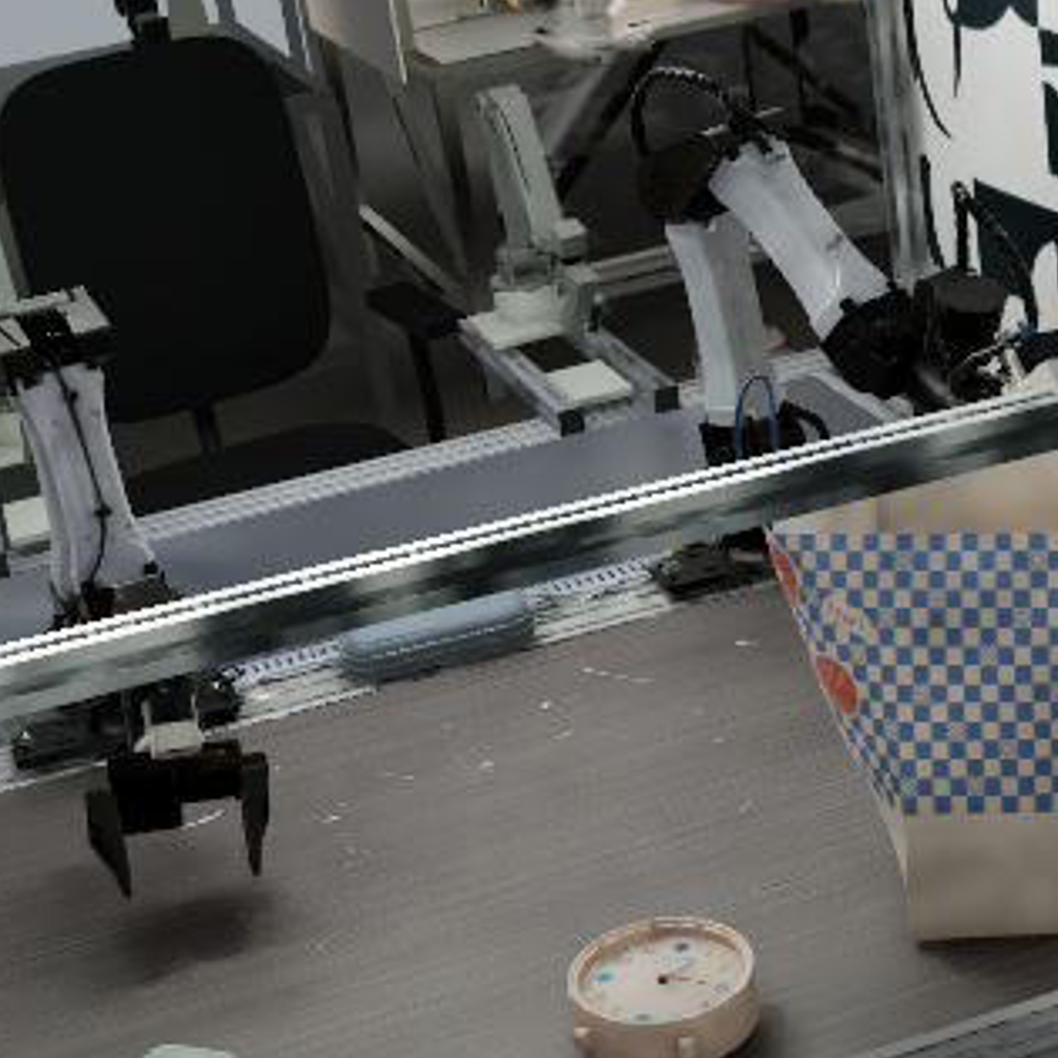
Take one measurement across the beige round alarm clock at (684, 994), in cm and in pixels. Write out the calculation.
True span ≈ 12.5 cm
Opposite edges: (567, 994), (759, 994)
Span in the image = 759 - 567 = 192 px
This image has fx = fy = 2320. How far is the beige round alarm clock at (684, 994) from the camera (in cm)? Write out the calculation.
Distance = focal length · true span / span in the image = 2320 · 12.5 / 192 = 151.0 cm
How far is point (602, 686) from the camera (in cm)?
201.9
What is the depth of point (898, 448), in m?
1.308
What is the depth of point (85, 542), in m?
1.843
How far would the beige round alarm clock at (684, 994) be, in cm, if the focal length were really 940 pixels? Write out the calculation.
Distance = focal length · true span / span in the image = 940 · 12.5 / 192 = 61.2 cm
